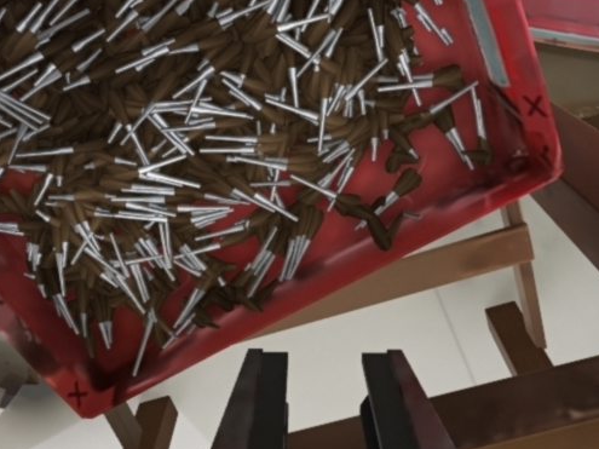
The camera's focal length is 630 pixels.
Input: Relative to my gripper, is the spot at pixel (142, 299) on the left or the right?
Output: Left, I think.
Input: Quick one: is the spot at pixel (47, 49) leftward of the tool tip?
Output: Yes
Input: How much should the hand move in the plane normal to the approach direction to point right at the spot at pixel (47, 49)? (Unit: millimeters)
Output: Shift 137 millimeters to the left and 104 millimeters up.
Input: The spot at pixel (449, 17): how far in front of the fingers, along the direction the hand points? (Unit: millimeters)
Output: 209 millimeters from the fingertips.
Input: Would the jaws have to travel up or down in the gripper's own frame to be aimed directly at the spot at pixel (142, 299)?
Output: Move the gripper down.
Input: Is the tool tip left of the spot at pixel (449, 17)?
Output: Yes
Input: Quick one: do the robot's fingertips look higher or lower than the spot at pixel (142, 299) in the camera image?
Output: In the camera image, the robot's fingertips appear lower than the spot at pixel (142, 299).
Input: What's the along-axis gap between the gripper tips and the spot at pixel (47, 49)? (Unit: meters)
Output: About 0.173 meters along the axis.
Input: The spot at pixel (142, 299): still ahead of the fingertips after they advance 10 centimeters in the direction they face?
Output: Yes
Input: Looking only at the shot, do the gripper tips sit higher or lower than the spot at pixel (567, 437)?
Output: The gripper tips are higher in the shot.
